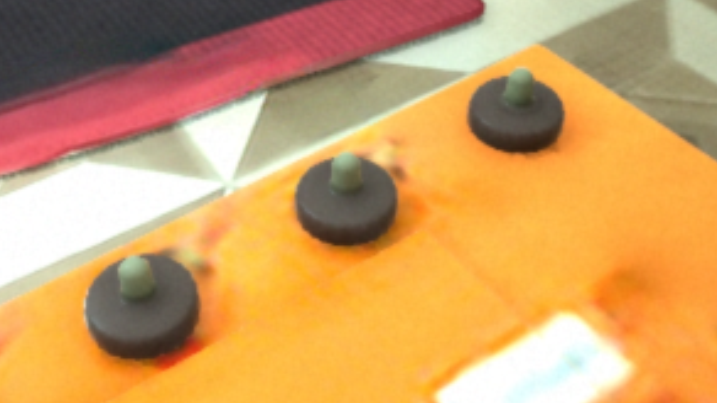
- Tell me the distance between the camera and the surface at [114, 207].
- I'd estimate 844 mm.
- Give me the range from the camera to the surface at [251, 224].
- Looks like 315 mm.
- Work out how far the surface at [605, 379] is from the camera's viewpoint.
- Looks like 274 mm.
- how much further back is the surface at [8, 156] compared to the surface at [701, 332]
- 585 mm more distance.
- I'm trying to tell which is farther from the camera, the surface at [674, 104] or the surface at [408, 136].
- I think the surface at [674, 104].
- Tell me the distance between the surface at [408, 136] and the surface at [674, 104].
- Around 683 mm, point to point.
